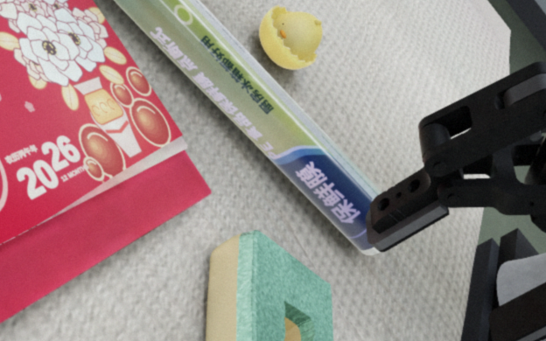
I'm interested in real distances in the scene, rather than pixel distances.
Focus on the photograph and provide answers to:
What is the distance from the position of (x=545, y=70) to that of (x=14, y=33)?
0.814ft

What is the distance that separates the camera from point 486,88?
47.8 cm

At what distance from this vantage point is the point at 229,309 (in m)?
0.582

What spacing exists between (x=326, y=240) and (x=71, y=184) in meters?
0.247

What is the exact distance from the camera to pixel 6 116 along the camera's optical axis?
519 millimetres

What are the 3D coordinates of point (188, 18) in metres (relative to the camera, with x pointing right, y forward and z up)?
(-0.048, 0.671, 0.086)

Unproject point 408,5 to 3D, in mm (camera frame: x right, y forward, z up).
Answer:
(123, 1092, 151)

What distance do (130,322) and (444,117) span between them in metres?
0.176

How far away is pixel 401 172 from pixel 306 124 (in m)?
0.190

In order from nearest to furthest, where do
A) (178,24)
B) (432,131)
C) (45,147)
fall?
(432,131) < (45,147) < (178,24)

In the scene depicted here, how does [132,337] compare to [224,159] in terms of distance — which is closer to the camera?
[132,337]

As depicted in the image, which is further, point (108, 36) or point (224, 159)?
point (224, 159)

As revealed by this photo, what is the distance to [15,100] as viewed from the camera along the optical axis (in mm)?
530

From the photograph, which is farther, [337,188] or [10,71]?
[337,188]

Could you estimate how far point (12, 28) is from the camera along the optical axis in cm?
56.1

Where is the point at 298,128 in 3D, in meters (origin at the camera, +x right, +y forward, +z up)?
(0.015, 0.706, 0.025)

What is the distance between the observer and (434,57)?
1.075 meters

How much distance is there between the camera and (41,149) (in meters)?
0.526

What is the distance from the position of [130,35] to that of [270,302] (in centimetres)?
18.6

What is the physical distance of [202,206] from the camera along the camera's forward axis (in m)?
0.647

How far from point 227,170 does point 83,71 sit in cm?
12.8

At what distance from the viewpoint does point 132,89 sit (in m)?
0.618

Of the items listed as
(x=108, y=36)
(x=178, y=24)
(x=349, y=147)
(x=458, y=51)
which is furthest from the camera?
(x=458, y=51)
